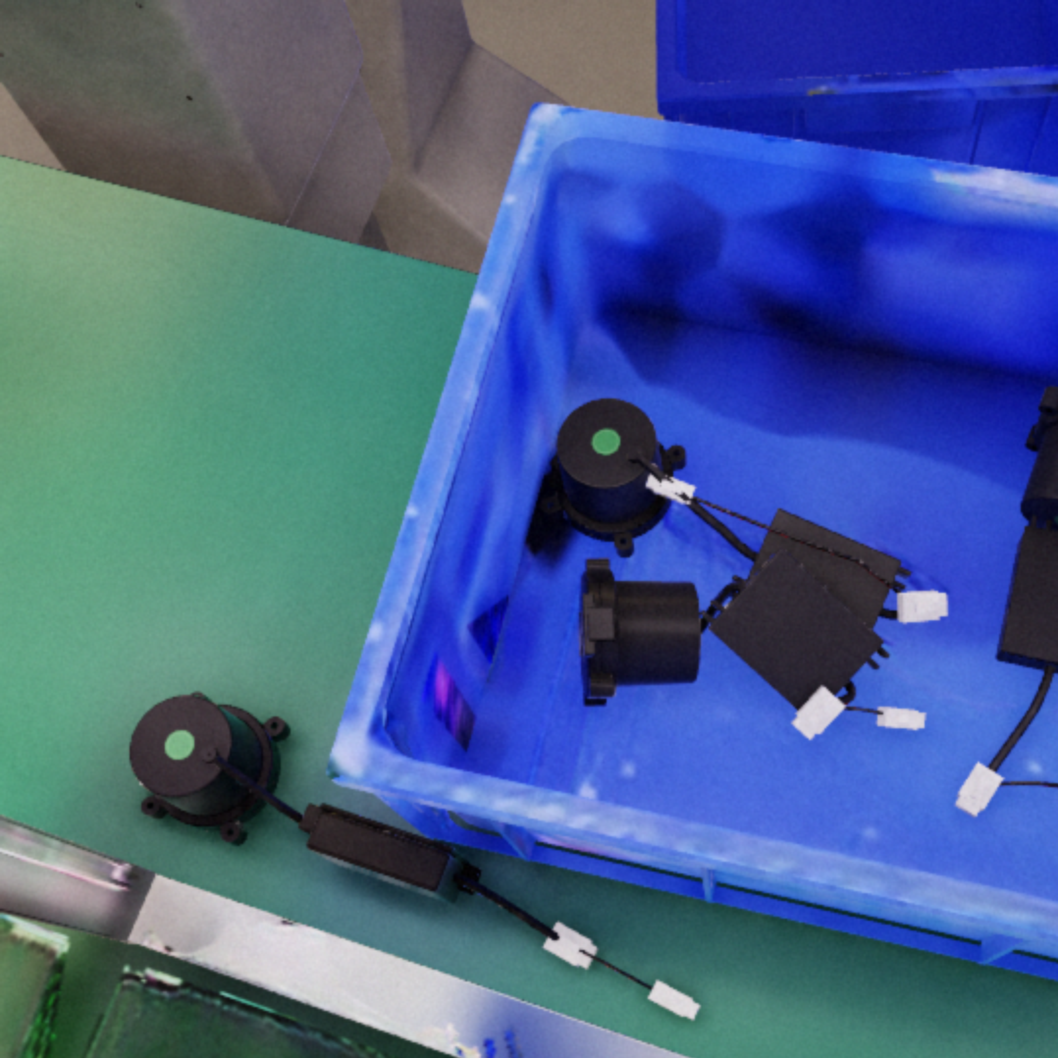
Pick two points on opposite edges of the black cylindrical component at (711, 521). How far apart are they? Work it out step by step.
Real span ~ 21.7 cm
Edges: (555, 445), (918, 622)
Span in the image = sqrt((918 - 555)**2 + (622 - 445)**2) = 404 px
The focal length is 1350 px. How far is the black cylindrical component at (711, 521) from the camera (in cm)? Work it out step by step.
Distance = focal length * real span / span in the image = 1350 * 21.7 / 404 = 72.5 cm
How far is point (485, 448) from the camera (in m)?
0.674
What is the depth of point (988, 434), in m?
0.786
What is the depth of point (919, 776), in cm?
72.5
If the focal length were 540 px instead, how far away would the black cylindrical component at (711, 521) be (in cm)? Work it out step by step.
Distance = focal length * real span / span in the image = 540 * 21.7 / 404 = 29.0 cm
